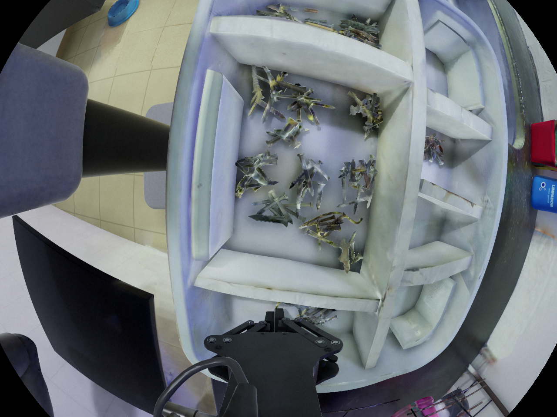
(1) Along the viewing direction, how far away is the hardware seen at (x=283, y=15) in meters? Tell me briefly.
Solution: About 0.134 m from the camera.
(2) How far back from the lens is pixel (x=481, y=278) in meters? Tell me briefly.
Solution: About 0.129 m from the camera.
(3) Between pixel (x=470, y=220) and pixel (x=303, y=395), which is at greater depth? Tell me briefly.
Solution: Pixel (x=470, y=220) is deeper.
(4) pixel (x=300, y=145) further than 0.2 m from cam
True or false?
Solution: false
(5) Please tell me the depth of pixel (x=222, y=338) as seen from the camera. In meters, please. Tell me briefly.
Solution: Estimated at 0.119 m.
